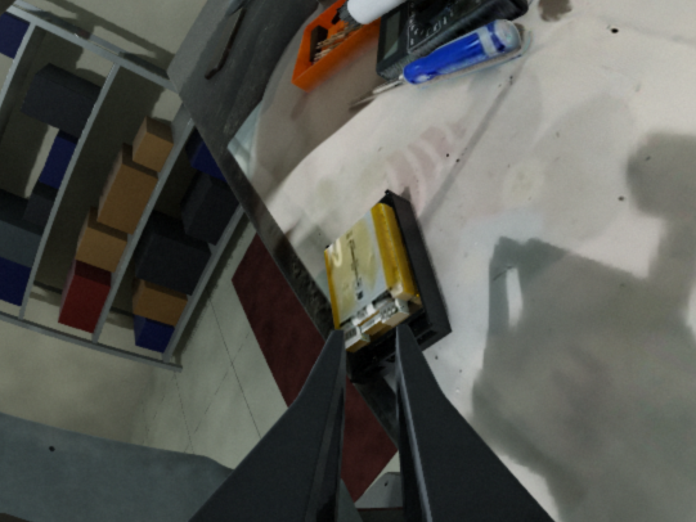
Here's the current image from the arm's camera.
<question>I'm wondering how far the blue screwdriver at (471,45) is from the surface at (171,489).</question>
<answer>345mm.</answer>
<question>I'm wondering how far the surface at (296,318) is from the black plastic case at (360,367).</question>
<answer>1503mm.</answer>
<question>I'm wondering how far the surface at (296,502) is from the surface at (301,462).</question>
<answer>10mm.</answer>
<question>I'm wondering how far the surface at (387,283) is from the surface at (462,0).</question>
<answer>189mm.</answer>
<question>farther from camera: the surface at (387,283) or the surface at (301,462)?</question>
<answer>The surface at (387,283).</answer>
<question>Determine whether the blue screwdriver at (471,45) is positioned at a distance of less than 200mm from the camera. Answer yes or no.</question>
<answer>No.</answer>
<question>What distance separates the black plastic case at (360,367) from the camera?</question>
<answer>271mm.</answer>
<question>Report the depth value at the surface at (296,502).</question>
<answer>76mm.</answer>
